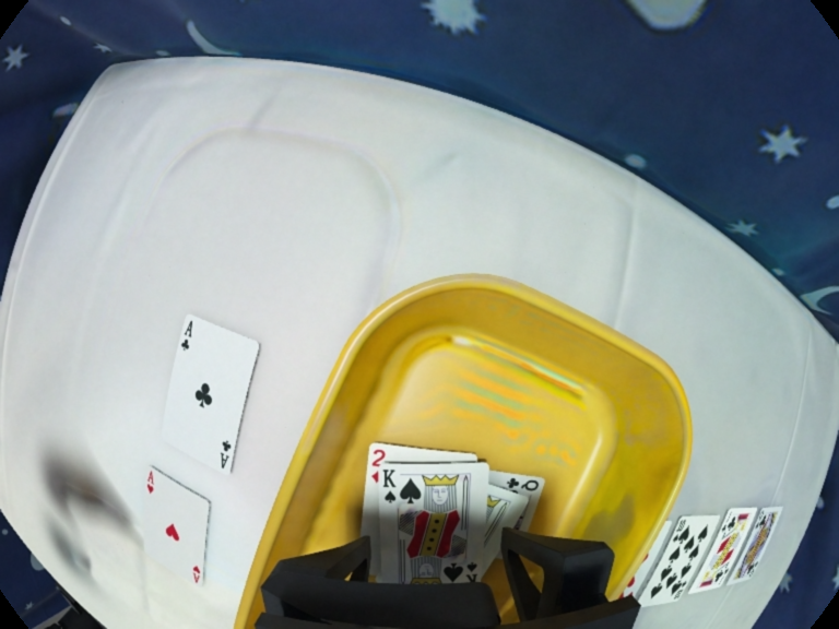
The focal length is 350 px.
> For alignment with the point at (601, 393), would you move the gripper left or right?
right
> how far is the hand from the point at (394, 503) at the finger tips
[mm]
32 mm
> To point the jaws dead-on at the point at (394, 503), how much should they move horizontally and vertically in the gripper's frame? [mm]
22 mm left; 22 mm up
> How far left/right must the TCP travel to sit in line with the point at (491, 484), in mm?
30 mm right
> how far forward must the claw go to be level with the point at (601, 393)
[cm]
1.1 cm
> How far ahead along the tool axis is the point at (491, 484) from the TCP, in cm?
1.4 cm
